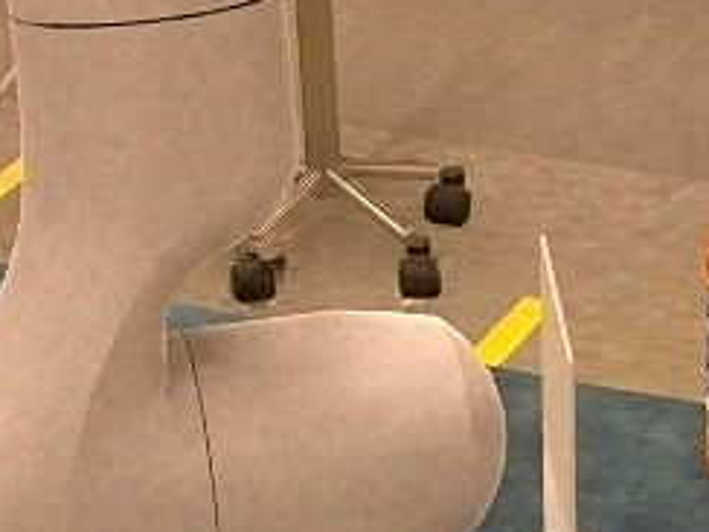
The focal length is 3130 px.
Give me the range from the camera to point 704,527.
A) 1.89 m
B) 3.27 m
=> A)
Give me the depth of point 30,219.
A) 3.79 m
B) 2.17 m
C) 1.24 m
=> C)
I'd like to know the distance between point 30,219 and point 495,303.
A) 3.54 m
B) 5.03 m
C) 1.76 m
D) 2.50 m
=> D)
